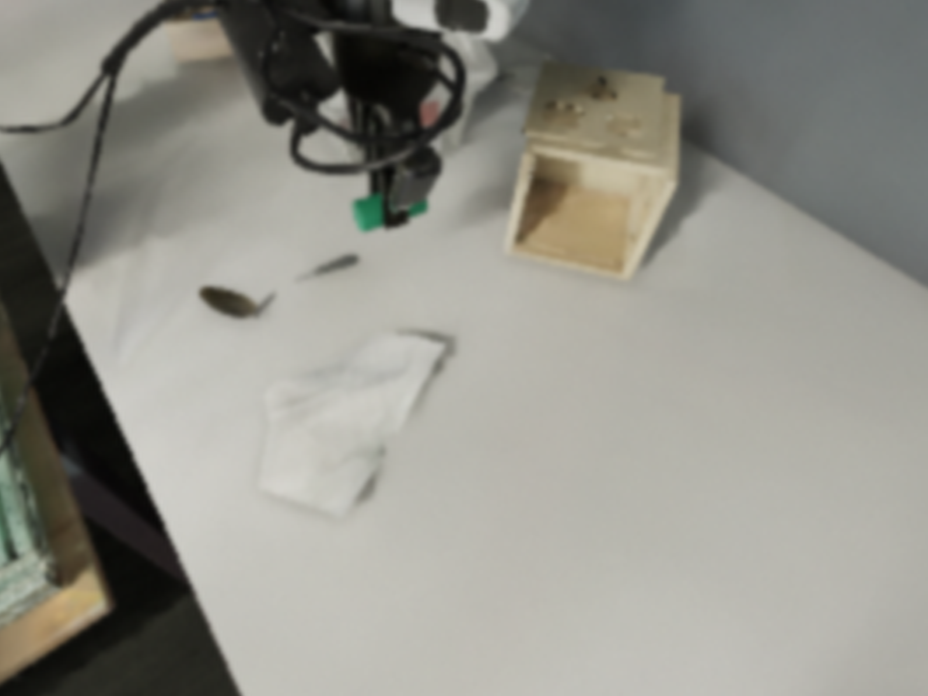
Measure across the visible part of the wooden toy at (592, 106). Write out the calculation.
Real size ≈ 12.7 cm
Opposite edges: (533, 96), (661, 118)
Size in pixels = √((661 − 533)² + (118 − 96)²) = 130 px
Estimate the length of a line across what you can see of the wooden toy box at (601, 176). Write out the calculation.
Real size ≈ 13.9 cm
Opposite edges: (522, 160), (672, 192)
Size in pixels = √((672 − 522)² + (192 − 160)²) = 153 px
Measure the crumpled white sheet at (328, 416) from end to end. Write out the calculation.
Real size ≈ 18.0 cm
Opposite edges: (285, 496), (375, 332)
Size in pixels = √((375 − 285)² + (496 − 332)²) = 187 px
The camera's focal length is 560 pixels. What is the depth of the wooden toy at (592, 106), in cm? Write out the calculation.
Depth = focal length × real size ÷ size in pixels = 560 × 12.7 ÷ 130 = 54.7 cm
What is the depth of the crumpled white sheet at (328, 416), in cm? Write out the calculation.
Depth = focal length × real size ÷ size in pixels = 560 × 18.0 ÷ 187 = 53.9 cm
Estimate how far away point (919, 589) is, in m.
0.434
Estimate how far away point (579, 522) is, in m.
0.466
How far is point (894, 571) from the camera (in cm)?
44.2
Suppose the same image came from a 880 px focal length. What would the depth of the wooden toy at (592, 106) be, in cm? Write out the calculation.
Depth = focal length × real size ÷ size in pixels = 880 × 12.7 ÷ 130 = 86.0 cm
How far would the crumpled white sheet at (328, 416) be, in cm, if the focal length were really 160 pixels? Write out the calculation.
Depth = focal length × real size ÷ size in pixels = 160 × 18.0 ÷ 187 = 15.4 cm
